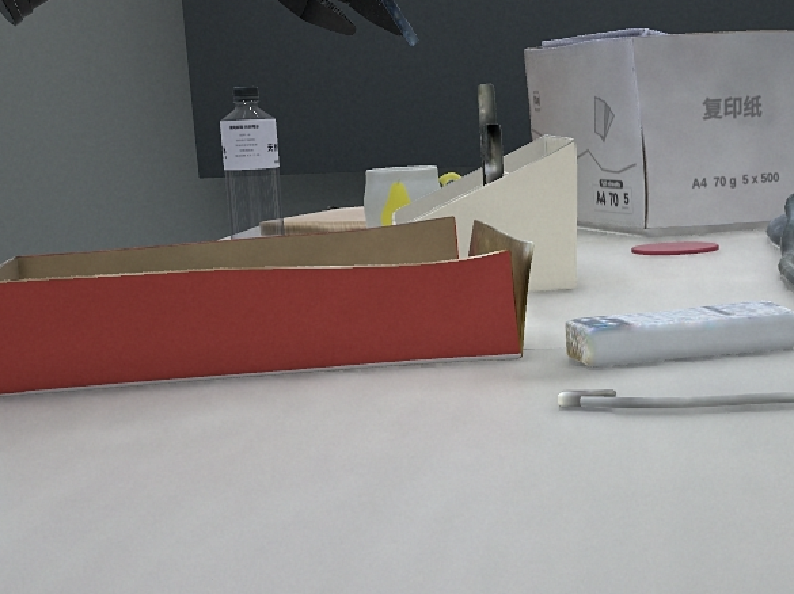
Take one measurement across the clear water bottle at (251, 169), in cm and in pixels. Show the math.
True size ~ 6.3 cm
Endpoints: (225, 171), (279, 167)
Size in pixels = sqrt((279 - 225)**2 + (171 - 167)**2) = 54 px
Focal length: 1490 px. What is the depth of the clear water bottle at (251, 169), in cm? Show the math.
Distance from the camera = focal length * true size / size in pixels = 1490 * 6.3 / 54 = 173.8 cm
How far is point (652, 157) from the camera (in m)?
1.68
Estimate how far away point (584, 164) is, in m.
1.81
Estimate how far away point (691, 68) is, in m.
1.69
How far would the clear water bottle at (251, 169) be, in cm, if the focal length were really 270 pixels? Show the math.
Distance from the camera = focal length * true size / size in pixels = 270 * 6.3 / 54 = 31.5 cm
